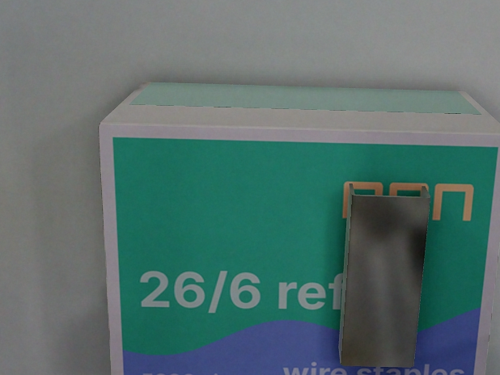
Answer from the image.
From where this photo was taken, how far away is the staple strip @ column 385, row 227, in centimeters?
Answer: 11
